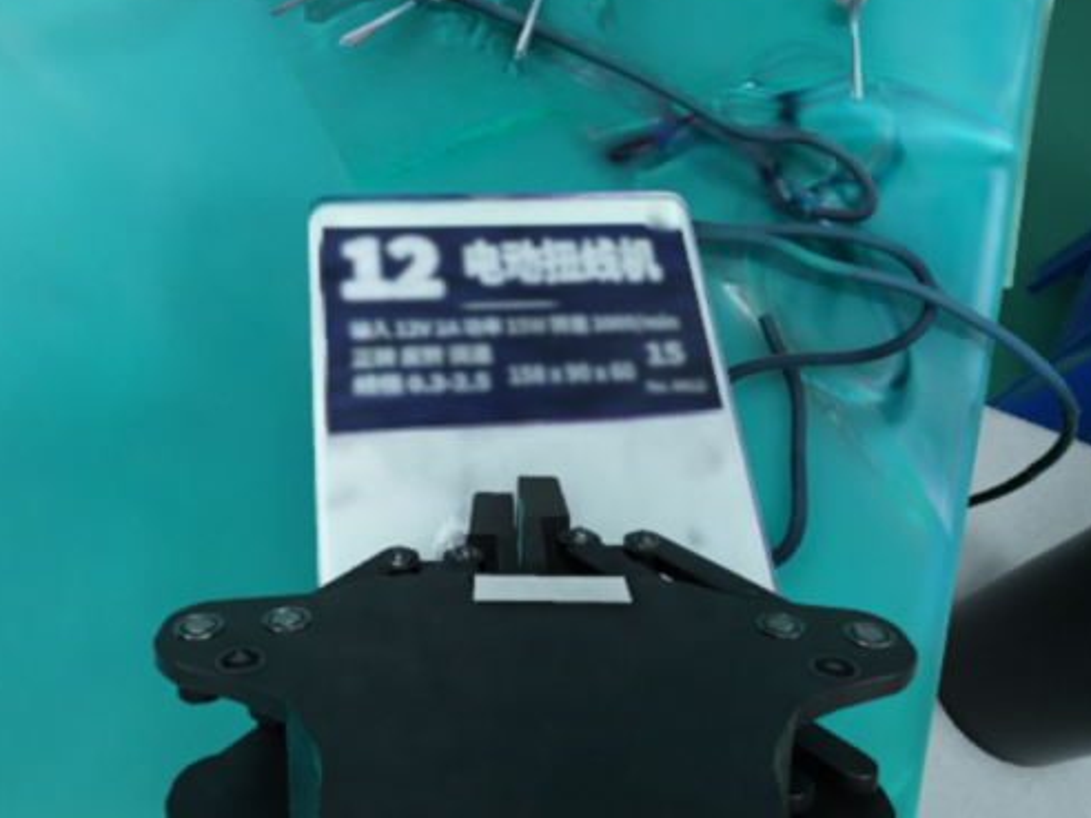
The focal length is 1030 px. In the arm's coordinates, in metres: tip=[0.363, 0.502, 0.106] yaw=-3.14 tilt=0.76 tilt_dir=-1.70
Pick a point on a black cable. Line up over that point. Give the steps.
Black cable: at (799, 488)
Spot straight below the gripper: (505, 530)
Offset right in the picture ≈ 0.090 m
Offset up in the picture ≈ 0.038 m
Picture right, in the arm's axes = (cos(yaw), sin(yaw)) = (cos(-3.14), sin(-3.14)) = (-1.000, -0.002)
Picture up, in the arm's axes = (-sin(yaw), cos(yaw)) = (0.002, -1.000)
Move = offset right × picture right + offset up × picture up = 0.090 × (-1.000, -0.002) + 0.038 × (0.002, -1.000) = (-0.090, -0.038) m
New position = tip + move = (0.363, 0.502) + (-0.090, -0.038) = (0.273, 0.464) m
Length of the move = √((-0.090)² + (-0.038)²) = 0.098 m
Lined up before moving (within 0.02 m)? 0.098 ≥ 0.02, so no
